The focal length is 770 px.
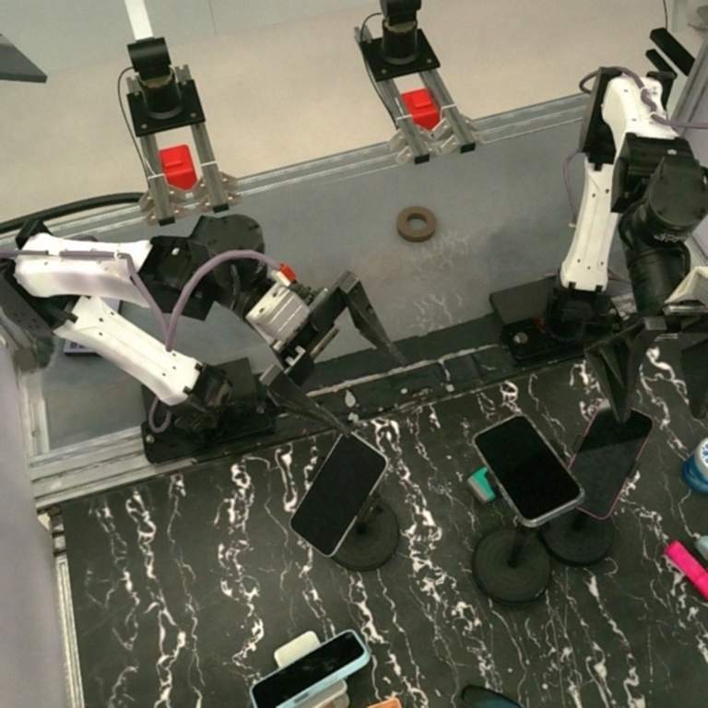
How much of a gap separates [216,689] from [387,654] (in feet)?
0.77

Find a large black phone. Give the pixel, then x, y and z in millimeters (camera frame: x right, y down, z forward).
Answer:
(514,455), at (186, 118, 895)

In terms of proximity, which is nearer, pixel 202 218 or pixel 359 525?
pixel 202 218

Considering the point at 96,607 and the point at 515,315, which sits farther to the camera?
the point at 515,315

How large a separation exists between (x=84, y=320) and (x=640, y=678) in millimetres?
874

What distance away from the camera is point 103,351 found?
1035 mm

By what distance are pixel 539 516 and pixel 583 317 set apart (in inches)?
17.67

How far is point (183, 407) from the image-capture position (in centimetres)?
108.8

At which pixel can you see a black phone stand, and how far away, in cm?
[374,517], 100.5 cm

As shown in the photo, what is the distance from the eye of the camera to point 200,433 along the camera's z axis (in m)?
1.17

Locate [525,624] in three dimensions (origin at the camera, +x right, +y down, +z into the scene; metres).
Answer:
(0.239, 0.376, 1.077)

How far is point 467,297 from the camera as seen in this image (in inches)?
53.59

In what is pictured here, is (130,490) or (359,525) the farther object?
(130,490)

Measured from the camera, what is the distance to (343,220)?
1.46m

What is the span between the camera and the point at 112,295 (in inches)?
35.10

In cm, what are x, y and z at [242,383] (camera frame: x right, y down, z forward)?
(-18.0, 4.9, 125.8)

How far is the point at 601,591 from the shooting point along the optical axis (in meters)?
1.10

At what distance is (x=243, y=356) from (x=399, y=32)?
0.76 meters

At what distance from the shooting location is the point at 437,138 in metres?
1.56
